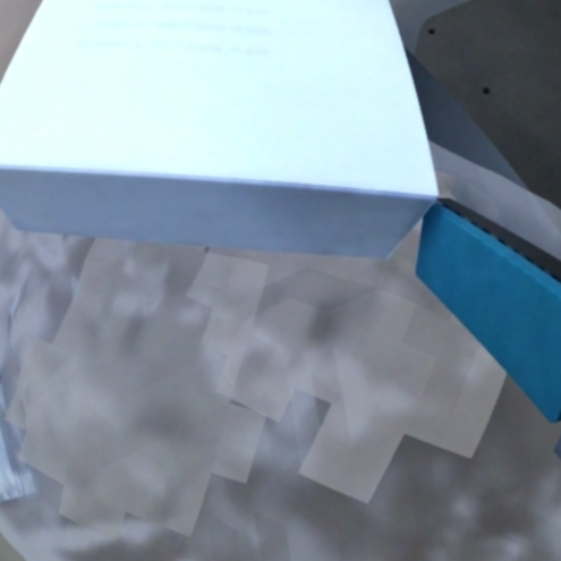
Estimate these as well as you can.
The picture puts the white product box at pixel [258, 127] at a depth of 3.1 inches.
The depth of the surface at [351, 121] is 3.3 inches.
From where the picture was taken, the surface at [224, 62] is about 3.3 inches away.
